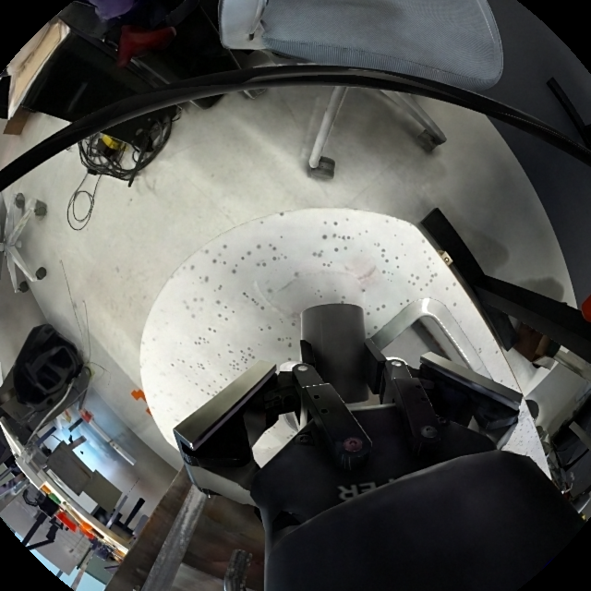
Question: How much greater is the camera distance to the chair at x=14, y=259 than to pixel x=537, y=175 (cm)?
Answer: 21.8

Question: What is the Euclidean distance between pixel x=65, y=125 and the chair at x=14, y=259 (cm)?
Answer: 77.7

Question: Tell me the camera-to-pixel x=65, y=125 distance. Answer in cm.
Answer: 71.2

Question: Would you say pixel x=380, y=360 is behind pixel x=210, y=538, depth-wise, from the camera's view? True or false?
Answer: False.

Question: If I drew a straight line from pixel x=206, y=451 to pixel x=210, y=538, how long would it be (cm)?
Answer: 30.0

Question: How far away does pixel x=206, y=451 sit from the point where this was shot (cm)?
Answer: 6.5

